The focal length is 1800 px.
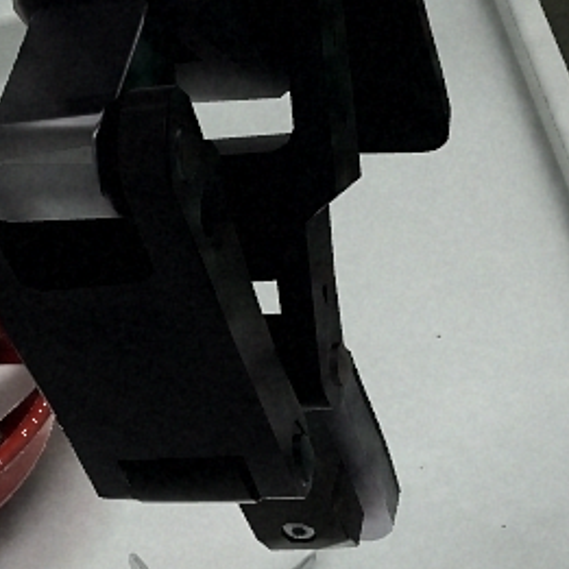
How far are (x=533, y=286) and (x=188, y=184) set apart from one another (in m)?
0.511

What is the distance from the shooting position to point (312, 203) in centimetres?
21.0

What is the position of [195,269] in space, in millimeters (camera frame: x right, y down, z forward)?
(-9, -1, 175)

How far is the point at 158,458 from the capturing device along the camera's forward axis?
0.660ft

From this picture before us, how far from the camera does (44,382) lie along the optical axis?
0.632 ft

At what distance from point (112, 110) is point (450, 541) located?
1.485 ft

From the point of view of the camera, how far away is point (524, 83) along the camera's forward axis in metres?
0.740

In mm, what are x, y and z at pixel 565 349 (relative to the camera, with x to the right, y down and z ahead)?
(102, 24, 650)

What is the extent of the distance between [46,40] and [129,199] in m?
0.022

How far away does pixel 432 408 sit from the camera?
0.645 meters

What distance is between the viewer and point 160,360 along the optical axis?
0.614 feet

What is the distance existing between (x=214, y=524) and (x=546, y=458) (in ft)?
0.386

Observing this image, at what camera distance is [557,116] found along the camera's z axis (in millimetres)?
694

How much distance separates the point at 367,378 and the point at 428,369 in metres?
0.023

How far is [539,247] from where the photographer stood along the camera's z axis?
685 mm

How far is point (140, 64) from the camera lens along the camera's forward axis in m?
0.178

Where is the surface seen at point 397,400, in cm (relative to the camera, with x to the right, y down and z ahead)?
(4.1, 4.2, 65.0)

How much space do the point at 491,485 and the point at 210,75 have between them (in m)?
0.429
